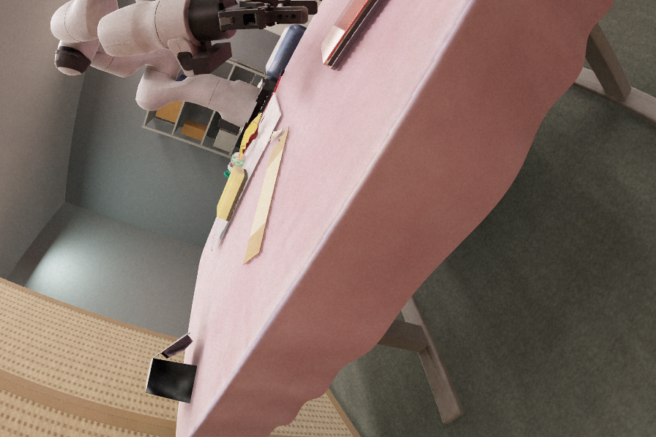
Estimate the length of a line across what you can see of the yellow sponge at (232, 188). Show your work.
Actual span ≈ 12.1 cm
Opposite edges: (221, 218), (242, 167)
Span in pixels = √((242 − 221)² + (218 − 167)²) = 55 px
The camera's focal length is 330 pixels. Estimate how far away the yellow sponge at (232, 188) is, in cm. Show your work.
Distance = focal length × actual span / span in pixels = 330 × 12.1 / 55 = 72.6 cm
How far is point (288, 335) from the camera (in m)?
0.331
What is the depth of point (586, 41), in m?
0.163
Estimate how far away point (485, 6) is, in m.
0.151
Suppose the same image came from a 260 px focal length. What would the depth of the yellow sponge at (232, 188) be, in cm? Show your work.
Distance = focal length × actual span / span in pixels = 260 × 12.1 / 55 = 57.2 cm
